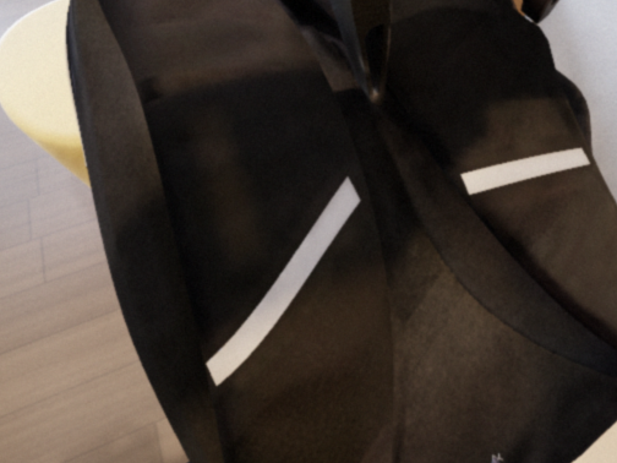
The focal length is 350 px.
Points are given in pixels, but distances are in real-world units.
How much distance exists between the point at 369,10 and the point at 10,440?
124.1 cm

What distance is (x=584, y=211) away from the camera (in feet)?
0.519

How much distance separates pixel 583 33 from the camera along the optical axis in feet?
1.086

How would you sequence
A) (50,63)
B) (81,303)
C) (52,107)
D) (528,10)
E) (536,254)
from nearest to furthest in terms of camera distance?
1. (536,254)
2. (528,10)
3. (52,107)
4. (50,63)
5. (81,303)

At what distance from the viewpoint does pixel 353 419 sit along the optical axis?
0.136 meters

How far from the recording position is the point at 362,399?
13.7cm

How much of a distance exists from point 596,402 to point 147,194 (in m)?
0.290

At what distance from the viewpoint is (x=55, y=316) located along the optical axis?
1.052 meters

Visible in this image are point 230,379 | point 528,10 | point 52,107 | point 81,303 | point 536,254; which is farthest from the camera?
point 81,303

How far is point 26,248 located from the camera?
1.155 meters

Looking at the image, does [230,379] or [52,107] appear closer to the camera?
[230,379]

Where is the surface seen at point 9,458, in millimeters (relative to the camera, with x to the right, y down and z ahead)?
(-718, 548, 901)

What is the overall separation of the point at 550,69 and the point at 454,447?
0.201 meters

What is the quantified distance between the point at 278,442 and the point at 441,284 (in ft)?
0.379

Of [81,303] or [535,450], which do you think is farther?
[81,303]

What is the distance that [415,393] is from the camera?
0.595 feet

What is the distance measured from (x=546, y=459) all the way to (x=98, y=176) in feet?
1.029

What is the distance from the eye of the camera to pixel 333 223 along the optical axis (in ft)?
0.462

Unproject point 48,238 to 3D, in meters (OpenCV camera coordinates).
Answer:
(-0.810, 0.021, 1.166)

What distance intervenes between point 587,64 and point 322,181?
365mm

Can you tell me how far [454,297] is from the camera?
0.194 metres

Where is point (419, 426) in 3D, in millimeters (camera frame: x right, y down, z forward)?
(58, 102, 181)

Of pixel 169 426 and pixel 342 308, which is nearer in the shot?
pixel 342 308
